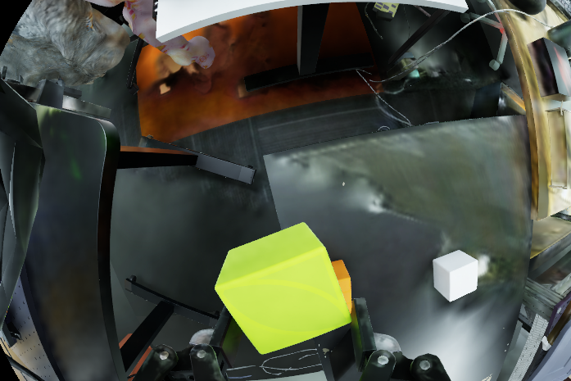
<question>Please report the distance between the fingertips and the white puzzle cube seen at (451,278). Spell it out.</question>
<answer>ten inches</answer>
